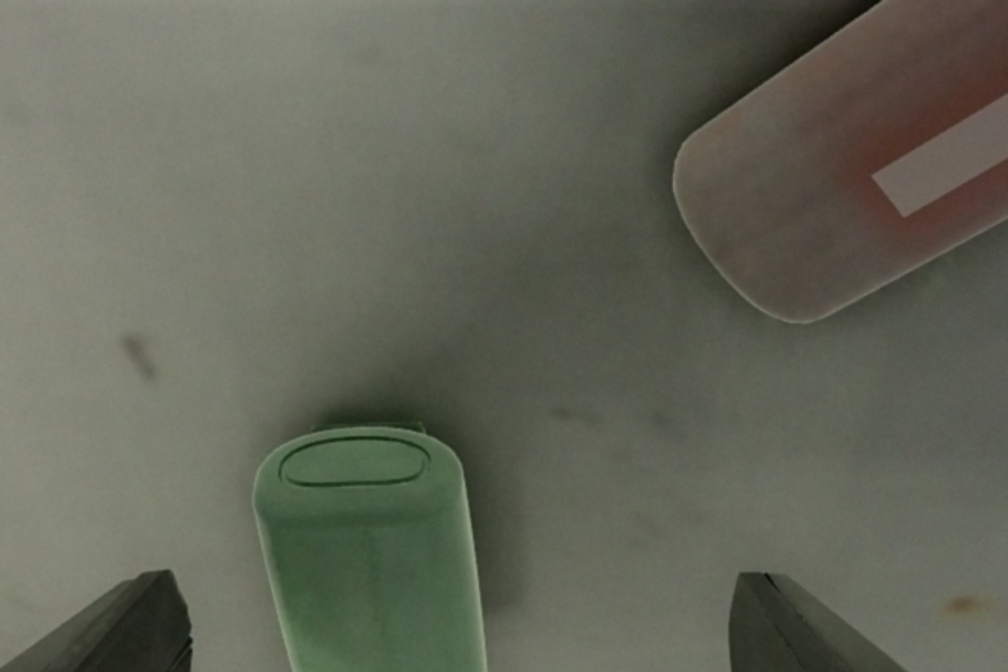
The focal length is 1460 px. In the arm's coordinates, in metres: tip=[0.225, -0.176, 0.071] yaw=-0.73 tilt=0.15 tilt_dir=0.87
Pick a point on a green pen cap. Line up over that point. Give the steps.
Green pen cap: at (346, 593)
Going straight down, the gripper lands at: (454, 370)
Offset right in the image: about -0.012 m
Offset up in the image: about -0.015 m
Image right, in the arm's axes = (cos(yaw), sin(yaw)) = (cos(-0.73), sin(-0.73)) = (0.745, -0.667)
Image up, in the arm's axes = (-sin(yaw), cos(yaw)) = (0.667, 0.745)
Move = offset right * image right + offset up * image up = -0.012 * (0.745, -0.667) + (-0.015) * (0.667, 0.745) = (-0.019, -0.003) m
Goal = tip + move = (0.225, -0.176) + (-0.019, -0.003) = (0.206, -0.179) m
Distance to move = sqrt((-0.019)^2 + (-0.003)^2) = 0.019 m
Lined up before the move (within 0.02 m)? 0.019 < 0.02, so yes
